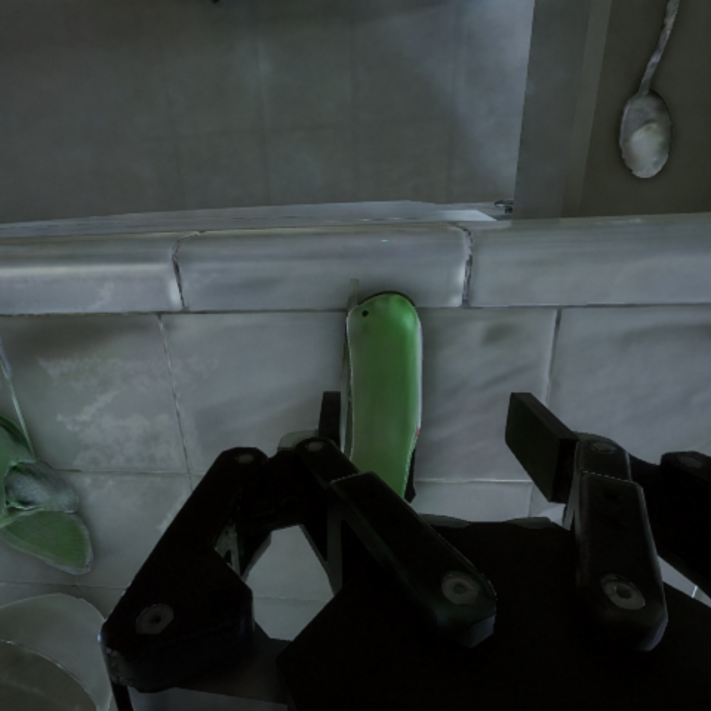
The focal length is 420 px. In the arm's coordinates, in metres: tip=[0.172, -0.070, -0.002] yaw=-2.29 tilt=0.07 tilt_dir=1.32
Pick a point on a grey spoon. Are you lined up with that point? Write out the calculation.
Grey spoon: pixel (636, 122)
Spot straight below the gripper: (408, 359)
Offset right in the image: about 0.190 m
Offset up in the image: about 0.132 m
Image right, in the arm's axes = (cos(yaw), sin(yaw)) = (cos(-2.29), sin(-2.29)) = (-0.659, -0.752)
Image up, in the arm's axes = (-sin(yaw), cos(yaw)) = (0.752, -0.659)
Move = offset right * image right + offset up * image up = 0.190 * (-0.659, -0.752) + 0.132 * (0.752, -0.659) = (-0.026, -0.230) m
Target = tip + move = (0.172, -0.070) + (-0.026, -0.230) = (0.146, -0.300) m
Distance to move = sqrt((-0.026)^2 + (-0.230)^2) = 0.231 m
Lined up (within 0.02 m)? 0.231 >= 0.02, so no
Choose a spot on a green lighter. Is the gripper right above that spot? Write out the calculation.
Green lighter: pixel (375, 424)
Spot straight below the gripper: (408, 359)
Offset right in the image: about -0.016 m
Offset up in the image: about -0.039 m
Image right, in the arm's axes = (cos(yaw), sin(yaw)) = (cos(-2.29), sin(-2.29)) = (-0.659, -0.752)
Image up, in the arm's axes = (-sin(yaw), cos(yaw)) = (0.752, -0.659)
Move = offset right * image right + offset up * image up = -0.016 * (-0.659, -0.752) + (-0.039) * (0.752, -0.659) = (-0.019, 0.038) m
Target = tip + move = (0.172, -0.070) + (-0.019, 0.038) = (0.153, -0.032) m
Distance to move = sqrt((-0.019)^2 + 0.038^2) = 0.042 m
Lined up (within 0.02 m)? 0.042 >= 0.02, so no
